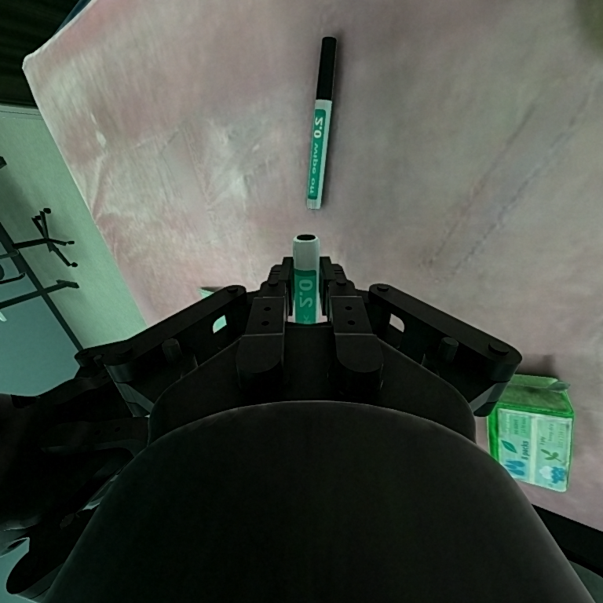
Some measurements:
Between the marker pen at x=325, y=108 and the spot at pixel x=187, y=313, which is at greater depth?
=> That's the marker pen at x=325, y=108.
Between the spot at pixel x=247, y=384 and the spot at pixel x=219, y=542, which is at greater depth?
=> That's the spot at pixel x=247, y=384.
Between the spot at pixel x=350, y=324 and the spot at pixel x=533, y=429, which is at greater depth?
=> That's the spot at pixel x=533, y=429.
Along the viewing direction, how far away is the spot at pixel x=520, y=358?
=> That's 7 cm.
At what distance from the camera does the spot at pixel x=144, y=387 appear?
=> Maybe 8 cm.
